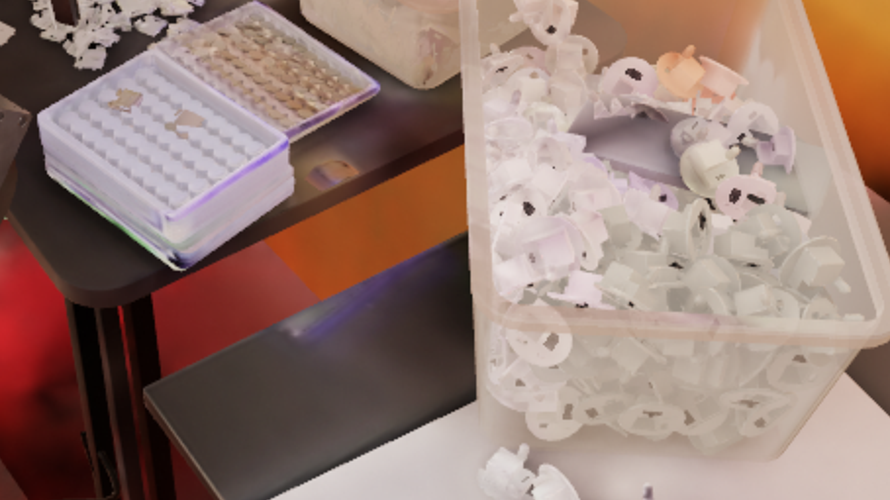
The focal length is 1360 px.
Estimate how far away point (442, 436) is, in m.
0.728
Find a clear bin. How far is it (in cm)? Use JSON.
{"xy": [579, 253], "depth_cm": 66.3}
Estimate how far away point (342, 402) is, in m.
0.750
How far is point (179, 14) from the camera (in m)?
0.987
